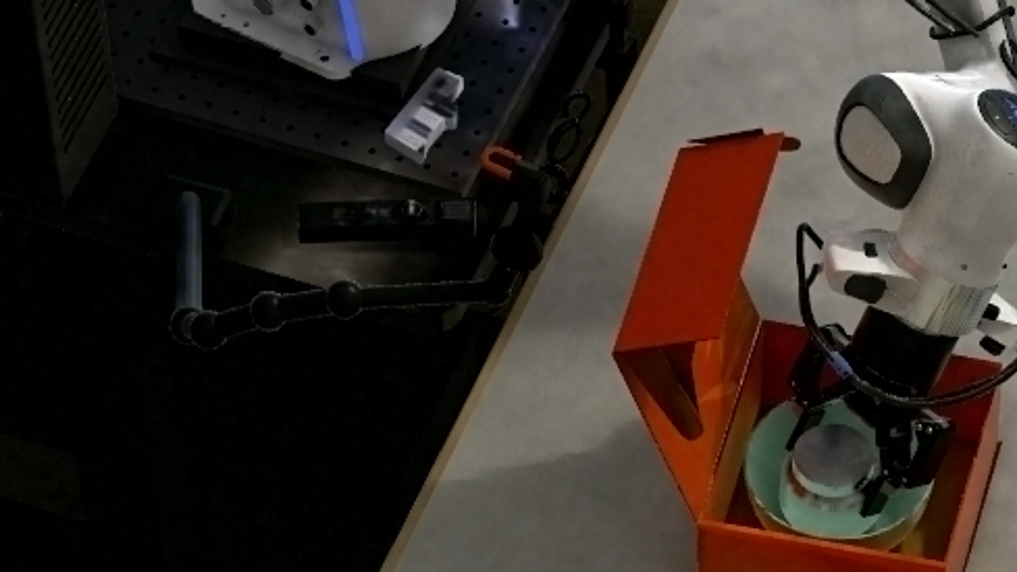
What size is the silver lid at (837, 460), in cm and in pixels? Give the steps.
Real span ≈ 6.3 cm
Opposite edges: (792, 460), (872, 460)
Span in the image = 872 - 792 = 80 px
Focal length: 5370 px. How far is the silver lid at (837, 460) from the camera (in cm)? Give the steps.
Distance from the camera = focal length * real span / span in the image = 5370 * 6.3 / 80 = 422.9 cm
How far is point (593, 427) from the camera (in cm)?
433.4
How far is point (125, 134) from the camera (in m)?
4.54
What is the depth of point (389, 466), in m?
4.95
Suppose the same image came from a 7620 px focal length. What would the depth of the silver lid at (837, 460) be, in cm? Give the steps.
Distance from the camera = focal length * real span / span in the image = 7620 * 6.3 / 80 = 600.1 cm
